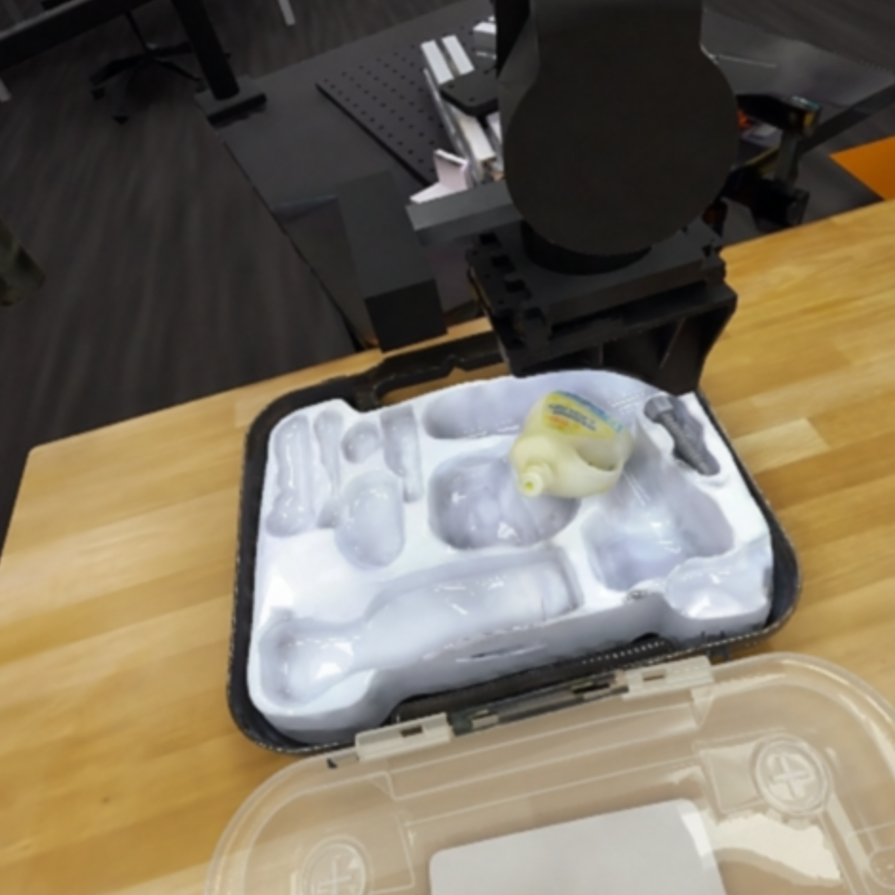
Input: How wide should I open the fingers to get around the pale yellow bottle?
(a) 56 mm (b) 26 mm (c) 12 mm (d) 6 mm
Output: (a)
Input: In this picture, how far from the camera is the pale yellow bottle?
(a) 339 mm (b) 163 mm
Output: (a)
